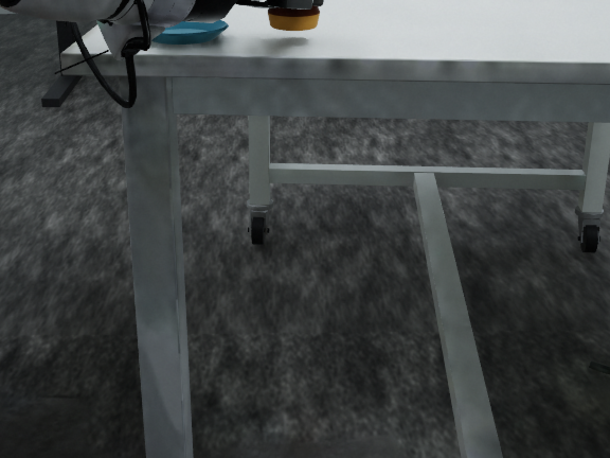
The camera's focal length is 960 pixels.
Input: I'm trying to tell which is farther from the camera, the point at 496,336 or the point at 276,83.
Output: The point at 496,336.
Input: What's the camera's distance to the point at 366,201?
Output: 2.80 m.
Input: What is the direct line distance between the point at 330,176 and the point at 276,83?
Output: 1.43 m.
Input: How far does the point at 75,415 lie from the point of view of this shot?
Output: 1.78 m.
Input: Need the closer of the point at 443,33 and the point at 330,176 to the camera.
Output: The point at 443,33.
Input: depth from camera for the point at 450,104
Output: 1.02 m.
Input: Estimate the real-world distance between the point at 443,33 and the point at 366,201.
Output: 1.77 m.
